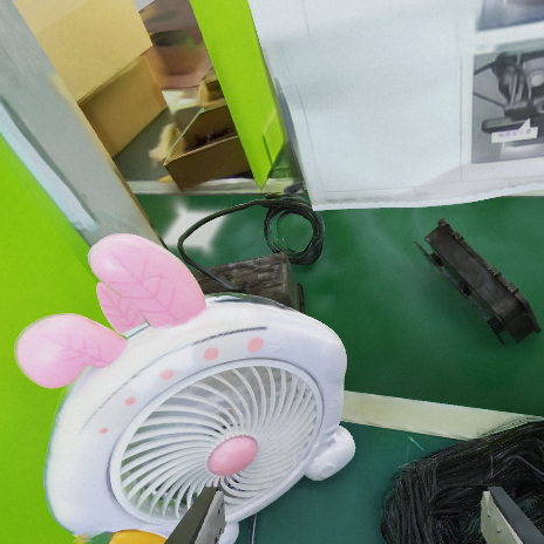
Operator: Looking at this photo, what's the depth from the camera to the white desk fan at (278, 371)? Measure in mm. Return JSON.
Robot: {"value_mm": 400}
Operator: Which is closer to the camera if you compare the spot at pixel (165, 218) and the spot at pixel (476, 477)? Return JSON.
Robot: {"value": "spot at pixel (476, 477)"}
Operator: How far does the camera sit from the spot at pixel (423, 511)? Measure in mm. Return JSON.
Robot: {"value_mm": 366}
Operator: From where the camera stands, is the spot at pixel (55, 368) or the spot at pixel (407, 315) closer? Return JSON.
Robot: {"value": "spot at pixel (55, 368)"}
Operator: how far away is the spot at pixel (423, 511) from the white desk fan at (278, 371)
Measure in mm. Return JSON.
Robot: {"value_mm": 187}
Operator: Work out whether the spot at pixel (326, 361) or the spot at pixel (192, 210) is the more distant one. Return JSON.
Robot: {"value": "spot at pixel (192, 210)"}
